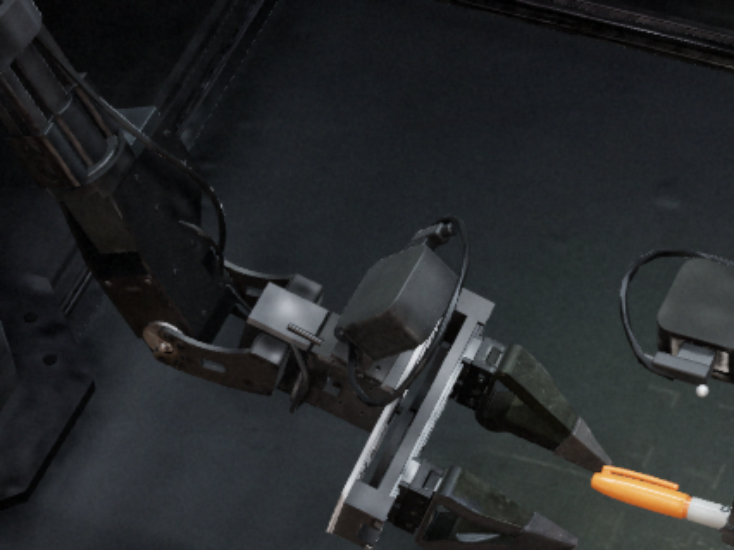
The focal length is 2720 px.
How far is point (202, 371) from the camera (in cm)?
138.1
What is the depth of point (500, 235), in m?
1.650
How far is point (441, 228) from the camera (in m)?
1.323
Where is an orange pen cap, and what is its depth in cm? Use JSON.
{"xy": [603, 483], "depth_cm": 138.2}
